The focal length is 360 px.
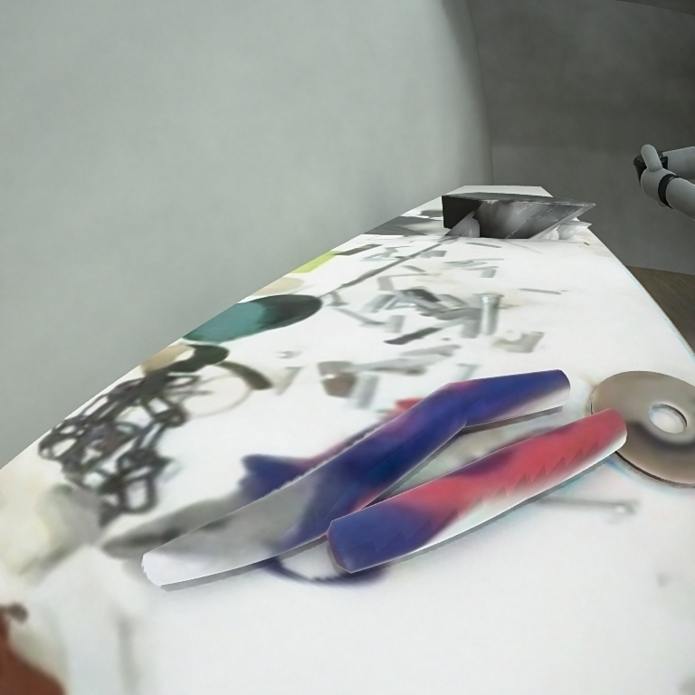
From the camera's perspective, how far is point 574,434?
0.345 feet

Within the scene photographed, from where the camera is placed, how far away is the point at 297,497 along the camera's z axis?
0.338 feet

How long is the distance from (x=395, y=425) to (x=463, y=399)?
32mm

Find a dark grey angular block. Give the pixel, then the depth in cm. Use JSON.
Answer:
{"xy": [491, 221], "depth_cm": 44.4}

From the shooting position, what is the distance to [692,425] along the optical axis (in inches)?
4.30

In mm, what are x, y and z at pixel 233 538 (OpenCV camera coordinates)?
(-34, 57, 93)

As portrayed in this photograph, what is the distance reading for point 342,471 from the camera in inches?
4.37

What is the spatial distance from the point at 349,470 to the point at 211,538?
0.049m

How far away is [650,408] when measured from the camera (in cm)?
12.8

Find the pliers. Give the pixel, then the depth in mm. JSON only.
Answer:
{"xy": [512, 473], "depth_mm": 99}

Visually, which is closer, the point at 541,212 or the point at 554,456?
the point at 554,456

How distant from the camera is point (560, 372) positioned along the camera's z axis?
0.143m

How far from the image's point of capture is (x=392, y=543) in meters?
0.090

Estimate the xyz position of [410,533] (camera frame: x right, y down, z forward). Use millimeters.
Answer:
(18, 52, 91)

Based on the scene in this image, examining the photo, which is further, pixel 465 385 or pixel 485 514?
pixel 465 385

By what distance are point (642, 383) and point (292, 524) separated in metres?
0.179

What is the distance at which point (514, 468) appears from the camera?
0.328 feet

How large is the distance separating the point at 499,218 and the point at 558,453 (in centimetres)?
41.5

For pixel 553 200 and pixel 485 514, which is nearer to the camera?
pixel 485 514
